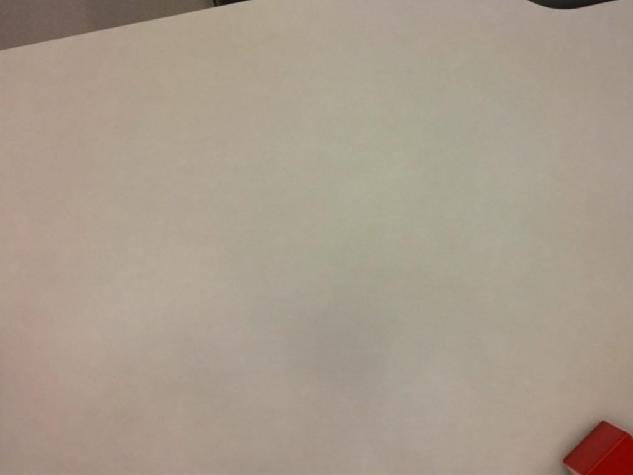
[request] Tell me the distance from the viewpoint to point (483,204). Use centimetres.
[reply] 23.2cm
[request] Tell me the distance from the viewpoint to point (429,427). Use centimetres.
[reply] 23.0cm
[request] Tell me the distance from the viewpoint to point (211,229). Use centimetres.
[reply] 22.4cm
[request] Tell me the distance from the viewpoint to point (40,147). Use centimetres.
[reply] 21.9cm
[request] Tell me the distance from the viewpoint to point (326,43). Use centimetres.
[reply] 22.7cm
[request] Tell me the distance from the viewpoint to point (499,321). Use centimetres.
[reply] 23.3cm
